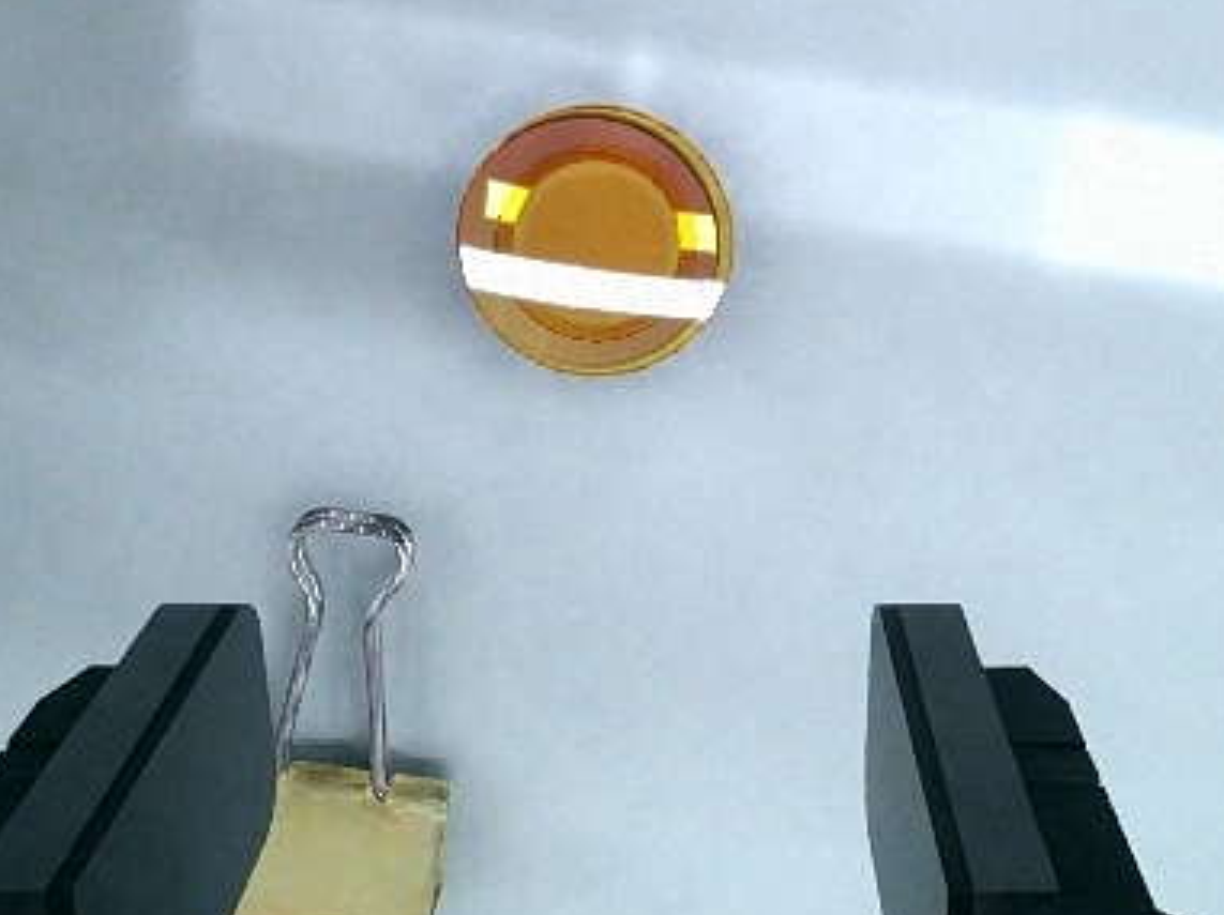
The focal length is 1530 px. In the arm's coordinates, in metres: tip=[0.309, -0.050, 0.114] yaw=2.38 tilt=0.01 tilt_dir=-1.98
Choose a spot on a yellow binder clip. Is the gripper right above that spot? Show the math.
Yellow binder clip: pixel (361, 849)
Going straight down, the gripper lands at: (613, 417)
Gap right in the image ≈ -0.033 m
Gap up in the image ≈ -0.057 m
Image right, in the arm's axes = (cos(yaw), sin(yaw)) = (cos(2.38), sin(2.38)) = (-0.724, 0.690)
Image up, in the arm's axes = (-sin(yaw), cos(yaw)) = (-0.690, -0.724)
Move = gap right * image right + gap up * image up = -0.033 * (-0.724, 0.690) + (-0.057) * (-0.690, -0.724) = (0.063, 0.018) m
Target = tip + move = (0.309, -0.050) + (0.063, 0.018) = (0.372, -0.032) m
Distance to move = sqrt(0.063^2 + 0.018^2) = 0.066 m
Lined up (within 0.02 m)? 0.066 >= 0.02, so no
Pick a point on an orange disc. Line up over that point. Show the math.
Orange disc: pixel (589, 187)
Going straight down, the gripper lands at: (613, 417)
Gap right in the image ≈ -0.001 m
Gap up in the image ≈ 0.032 m
Image right, in the arm's axes = (cos(yaw), sin(yaw)) = (cos(2.38), sin(2.38)) = (-0.724, 0.690)
Image up, in the arm's axes = (-sin(yaw), cos(yaw)) = (-0.690, -0.724)
Move = gap right * image right + gap up * image up = -0.001 * (-0.724, 0.690) + 0.032 * (-0.690, -0.724) = (-0.021, -0.024) m
Target = tip + move = (0.309, -0.050) + (-0.021, -0.024) = (0.288, -0.074) m
Distance to move = sqrt((-0.021)^2 + (-0.024)^2) = 0.032 m
Lined up already (within 0.02 m)? 0.032 >= 0.02, so no
